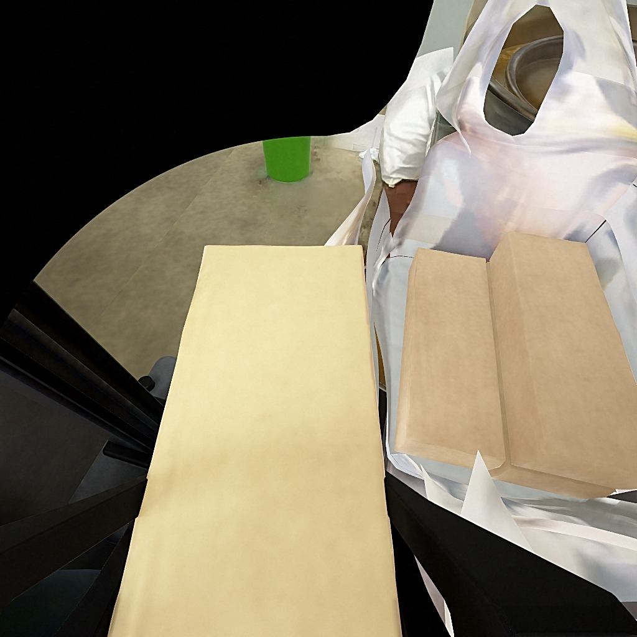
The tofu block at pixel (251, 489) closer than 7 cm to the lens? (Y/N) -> N.
